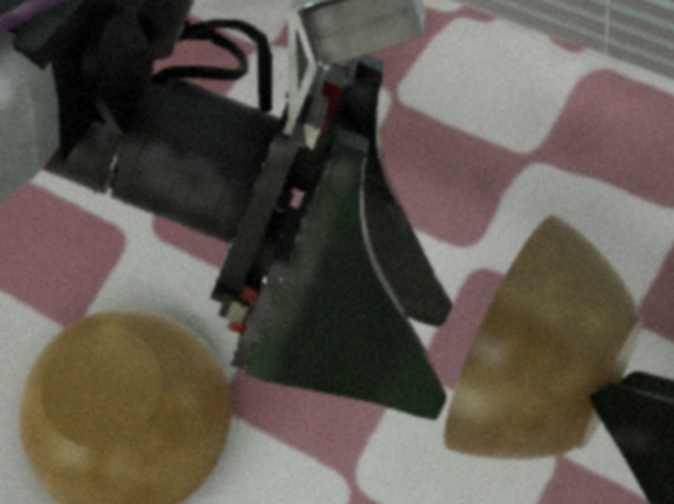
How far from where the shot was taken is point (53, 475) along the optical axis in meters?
0.867

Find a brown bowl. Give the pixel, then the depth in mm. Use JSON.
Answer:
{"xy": [525, 399], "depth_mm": 723}

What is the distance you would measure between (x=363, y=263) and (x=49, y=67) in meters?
0.144

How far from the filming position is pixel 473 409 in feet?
2.390

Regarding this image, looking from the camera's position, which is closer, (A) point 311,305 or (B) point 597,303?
(A) point 311,305

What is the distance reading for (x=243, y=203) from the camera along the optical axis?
2.159 ft

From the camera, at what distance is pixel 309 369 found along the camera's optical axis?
25.32 inches

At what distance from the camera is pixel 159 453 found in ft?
2.800

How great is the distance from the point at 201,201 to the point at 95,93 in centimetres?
8.0

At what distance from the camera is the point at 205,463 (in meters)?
0.878

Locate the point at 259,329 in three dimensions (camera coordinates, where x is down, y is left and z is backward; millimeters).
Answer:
(29, 30, -633)

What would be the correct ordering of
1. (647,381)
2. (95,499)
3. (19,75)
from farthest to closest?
(95,499) > (647,381) > (19,75)

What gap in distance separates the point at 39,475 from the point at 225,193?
290mm

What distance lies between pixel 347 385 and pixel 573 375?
0.120 metres

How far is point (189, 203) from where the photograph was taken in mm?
661

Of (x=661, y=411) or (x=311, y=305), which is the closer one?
(x=311, y=305)

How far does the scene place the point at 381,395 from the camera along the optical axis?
65.8 cm

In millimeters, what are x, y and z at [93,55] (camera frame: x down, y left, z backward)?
(-71, 87, -585)
